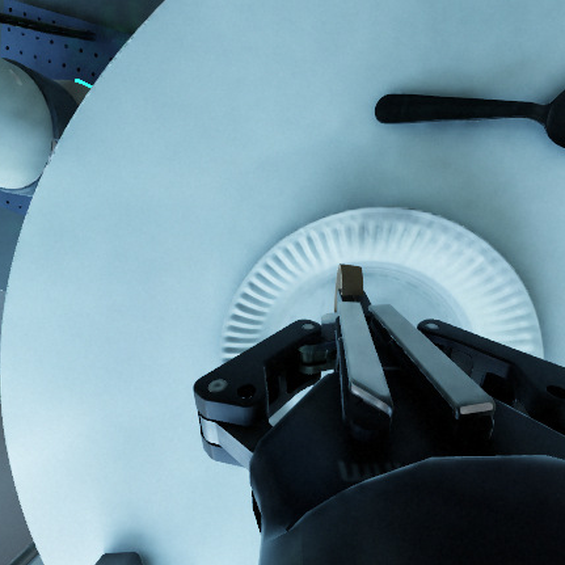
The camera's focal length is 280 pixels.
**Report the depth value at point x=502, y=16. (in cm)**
approximately 17.0 centimeters

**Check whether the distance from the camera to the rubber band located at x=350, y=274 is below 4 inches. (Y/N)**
N

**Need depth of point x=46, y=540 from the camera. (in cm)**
approximately 31.3 centimeters

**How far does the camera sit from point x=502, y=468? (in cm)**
approximately 3.4 centimeters

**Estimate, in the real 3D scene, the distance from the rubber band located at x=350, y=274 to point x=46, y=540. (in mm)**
approximately 445 millimeters

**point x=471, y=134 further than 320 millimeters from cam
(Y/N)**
N

